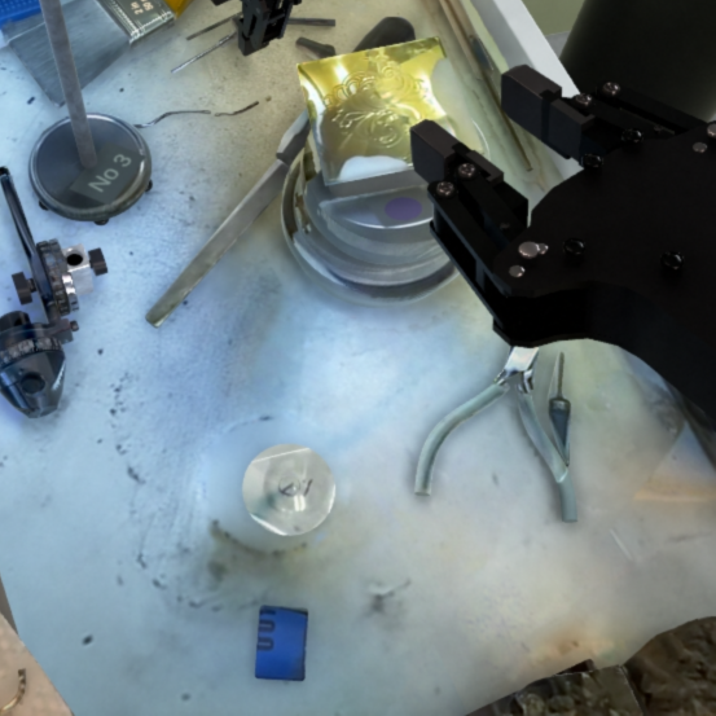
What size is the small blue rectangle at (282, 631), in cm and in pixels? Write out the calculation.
True span ≈ 3.6 cm
Edges: (279, 679), (284, 606)
Span in the image = sqrt((284 - 279)^2 + (679 - 606)^2) = 73 px
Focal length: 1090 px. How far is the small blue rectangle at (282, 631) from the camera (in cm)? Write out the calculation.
Distance = focal length * true span / span in the image = 1090 * 3.6 / 73 = 53.8 cm
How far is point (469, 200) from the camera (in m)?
0.326
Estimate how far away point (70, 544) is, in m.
0.567
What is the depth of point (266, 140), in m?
0.670
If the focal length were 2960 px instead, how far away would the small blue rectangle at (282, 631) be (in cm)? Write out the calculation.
Distance = focal length * true span / span in the image = 2960 * 3.6 / 73 = 146.0 cm
